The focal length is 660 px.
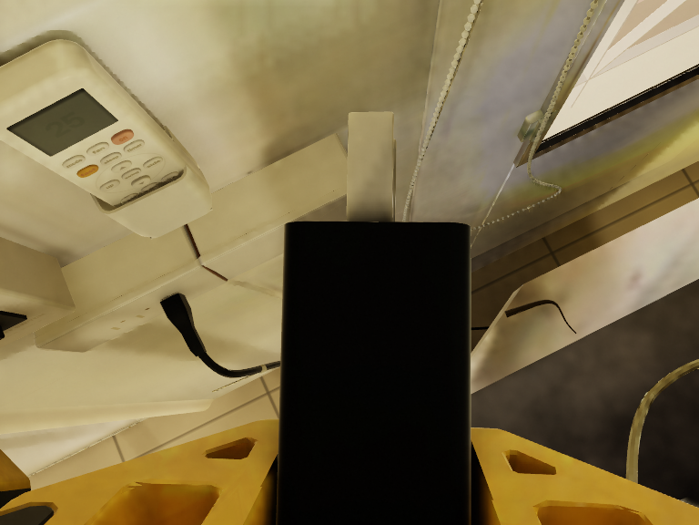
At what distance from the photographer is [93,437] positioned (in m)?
1.58

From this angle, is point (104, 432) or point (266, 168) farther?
point (104, 432)

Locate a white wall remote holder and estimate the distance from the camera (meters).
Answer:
[172,197], 0.363 meters

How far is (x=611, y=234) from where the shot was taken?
1684mm

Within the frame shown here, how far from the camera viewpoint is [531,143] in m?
0.70

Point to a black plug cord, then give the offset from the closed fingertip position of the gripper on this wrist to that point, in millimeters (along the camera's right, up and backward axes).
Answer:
(179, 306), offset (-124, -4, -375)

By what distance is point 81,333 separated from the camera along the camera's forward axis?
46.0cm

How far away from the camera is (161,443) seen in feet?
5.47

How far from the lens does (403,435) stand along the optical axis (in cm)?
7.5

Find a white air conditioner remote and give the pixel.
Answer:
[46,123]

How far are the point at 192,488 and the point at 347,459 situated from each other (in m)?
0.02

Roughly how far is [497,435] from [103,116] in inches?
9.26

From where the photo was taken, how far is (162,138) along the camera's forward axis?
0.32 meters

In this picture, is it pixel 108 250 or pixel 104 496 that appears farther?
pixel 108 250

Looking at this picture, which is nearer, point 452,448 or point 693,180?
point 452,448

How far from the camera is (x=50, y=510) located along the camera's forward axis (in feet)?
0.22

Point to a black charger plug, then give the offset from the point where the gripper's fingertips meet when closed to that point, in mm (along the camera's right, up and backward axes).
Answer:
(379, 456), offset (-1, 5, 21)

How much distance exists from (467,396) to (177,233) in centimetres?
40.1

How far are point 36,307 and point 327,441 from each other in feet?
1.20

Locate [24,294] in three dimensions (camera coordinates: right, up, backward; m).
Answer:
(-0.182, -0.018, -0.371)

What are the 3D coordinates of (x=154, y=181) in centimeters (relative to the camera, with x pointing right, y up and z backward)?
(-10.2, 4.2, -34.7)
